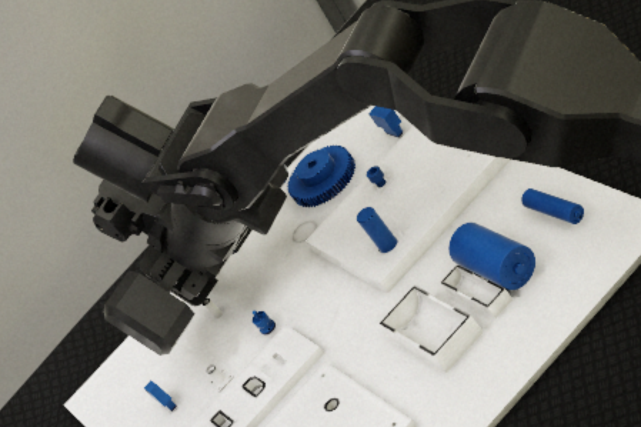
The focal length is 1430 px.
Please tell me how long the large blue cylinder at (516, 269) is. Use metres. Leave out the unit. -> 0.066
How far should the jaws open to grab the large blue cylinder at (516, 269)? Use metres. Leave out the unit. -> 0.034
how wide the large blue gear is? Use metres. Leave out the unit. -> 0.062
If I'm looking through this camera, how far away is the blue peg at (386, 237)? Use metres. Leave out the unit. -> 1.091
